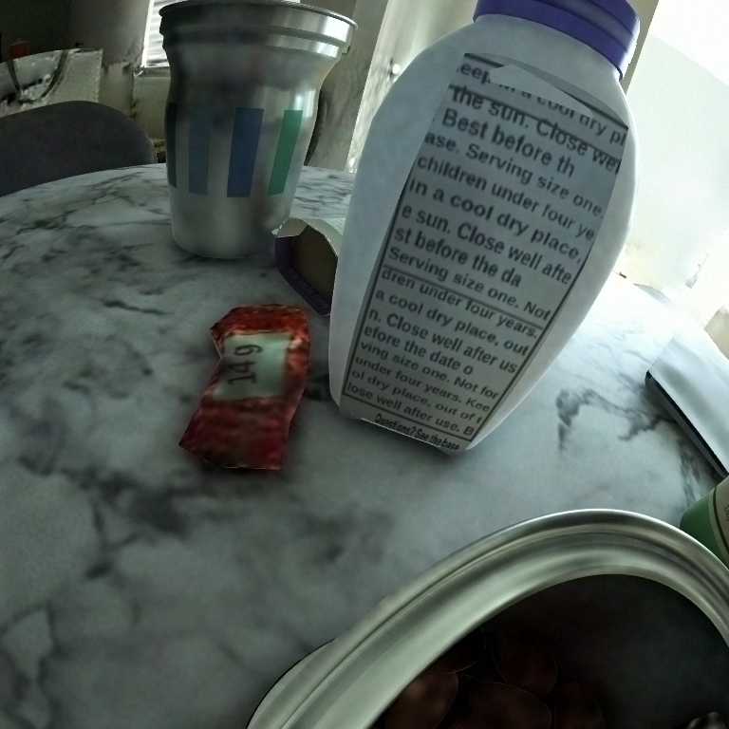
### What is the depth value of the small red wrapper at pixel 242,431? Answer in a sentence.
The small red wrapper at pixel 242,431 sits 0.097 m from the camera.

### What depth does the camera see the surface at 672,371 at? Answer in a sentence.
The camera depth at the surface at 672,371 is 0.183 m.

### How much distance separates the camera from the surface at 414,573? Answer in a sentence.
The surface at 414,573 lies at roughly 0.089 m from the camera.

